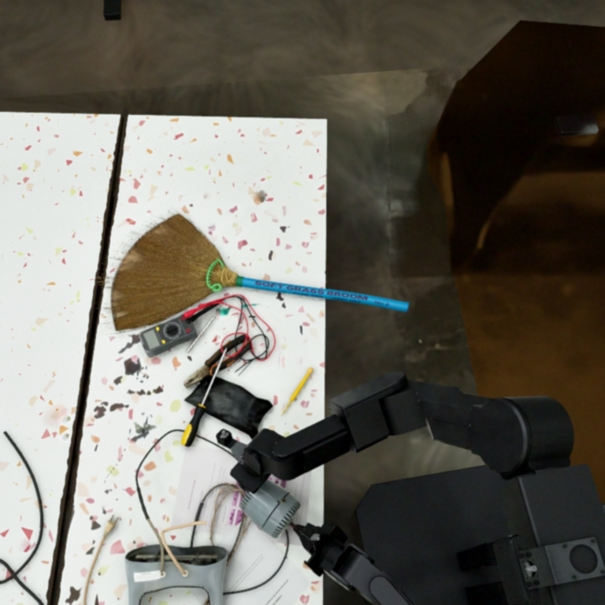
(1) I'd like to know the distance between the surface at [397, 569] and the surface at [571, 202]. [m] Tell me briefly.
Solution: Just about 1.60 m.
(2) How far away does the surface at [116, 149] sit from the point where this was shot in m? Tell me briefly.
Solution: Maybe 2.00 m.
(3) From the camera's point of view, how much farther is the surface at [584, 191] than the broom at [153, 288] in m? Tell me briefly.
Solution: That's about 1.00 m.
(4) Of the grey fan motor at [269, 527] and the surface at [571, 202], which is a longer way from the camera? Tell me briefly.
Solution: It would be the surface at [571, 202].
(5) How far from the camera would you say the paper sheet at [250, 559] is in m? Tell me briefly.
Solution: Close to 1.57 m.
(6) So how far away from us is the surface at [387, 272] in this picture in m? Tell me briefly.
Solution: Looks like 2.67 m.
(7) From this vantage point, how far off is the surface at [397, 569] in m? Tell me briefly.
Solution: Close to 2.02 m.
